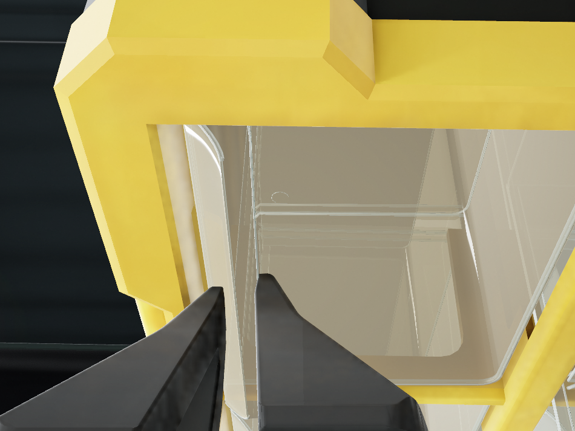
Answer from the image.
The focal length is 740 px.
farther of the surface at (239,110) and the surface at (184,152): the surface at (184,152)
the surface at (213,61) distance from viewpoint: 4.3 in
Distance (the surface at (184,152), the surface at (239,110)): 1.2 in
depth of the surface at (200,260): 6.6 in
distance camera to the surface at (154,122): 4.7 in
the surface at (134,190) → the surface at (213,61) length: 1.3 in
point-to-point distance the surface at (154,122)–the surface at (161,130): 0.2 in
